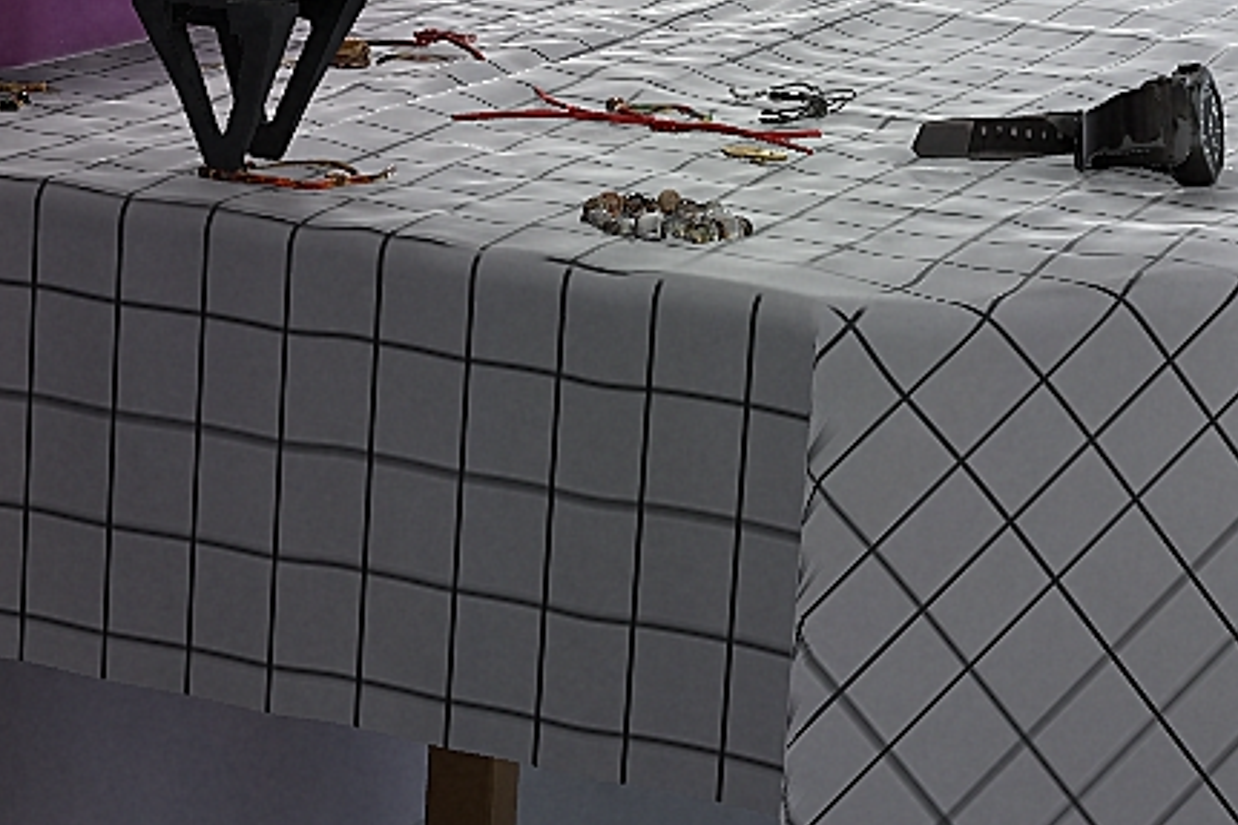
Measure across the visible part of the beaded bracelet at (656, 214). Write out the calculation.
True size ≈ 6.6 cm
Opposite edges: (583, 211), (749, 220)
Size in the image = √((749 - 583)² + (220 - 211)²) = 166 px
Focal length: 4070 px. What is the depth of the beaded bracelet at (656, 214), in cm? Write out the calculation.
Depth = focal length · true size / size in the image = 4070 · 6.6 / 166 = 161.8 cm
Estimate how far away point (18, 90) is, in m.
1.80
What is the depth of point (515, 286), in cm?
155.4
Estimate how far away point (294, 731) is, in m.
2.79
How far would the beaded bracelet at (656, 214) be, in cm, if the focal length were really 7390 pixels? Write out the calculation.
Depth = focal length · true size / size in the image = 7390 · 6.6 / 166 = 293.8 cm
